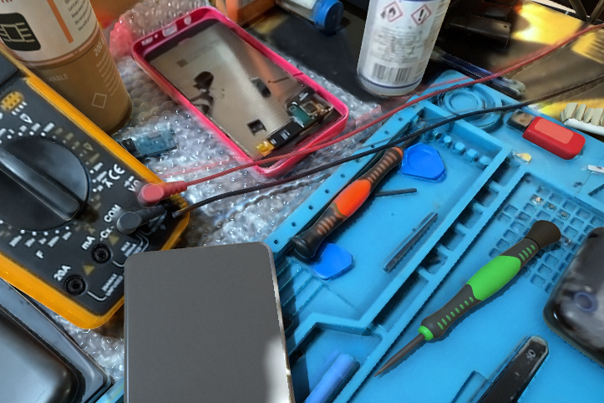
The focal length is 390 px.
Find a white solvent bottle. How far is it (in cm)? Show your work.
Pixel: (391, 56)
Opposite edges: (364, 29), (435, 43)
Size in pixels = √((435 − 364)² + (43 − 29)²) = 72 px
Physical size ≈ 4.6 cm
Distance = focal length × physical size / size in pixels = 390 × 4.6 / 72 = 24.9 cm
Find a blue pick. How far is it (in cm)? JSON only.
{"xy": [337, 261], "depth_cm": 22.0}
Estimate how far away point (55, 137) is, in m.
0.193
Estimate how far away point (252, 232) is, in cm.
23.3
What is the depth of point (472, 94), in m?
0.268
